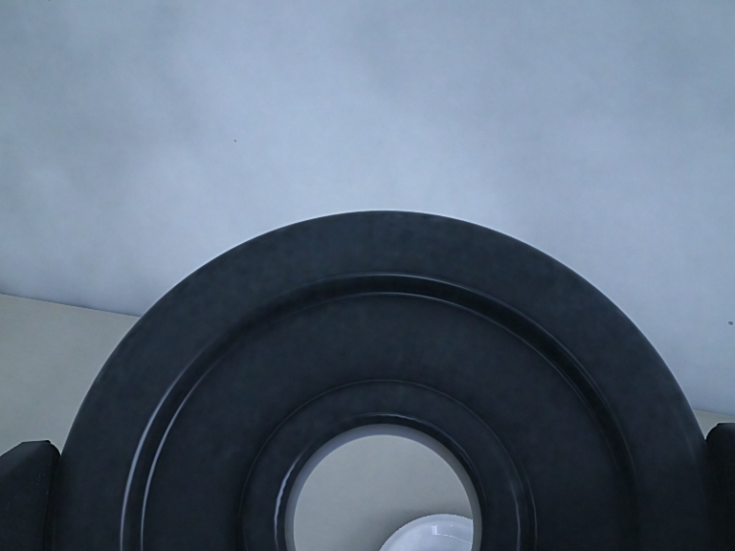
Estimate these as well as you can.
From the camera's viewpoint, the farther of pixel (213, 409) and pixel (593, 183) is pixel (593, 183).
Depth comparison of pixel (567, 25) and pixel (567, 248): the farther is pixel (567, 248).
Of pixel (618, 78) and pixel (679, 441), the camera is farther from pixel (618, 78).
As far as I can tell, pixel (345, 20) is 454 millimetres from the camera.
Pixel (618, 78) lies at a distance from pixel (679, 441) of about 309 millimetres.
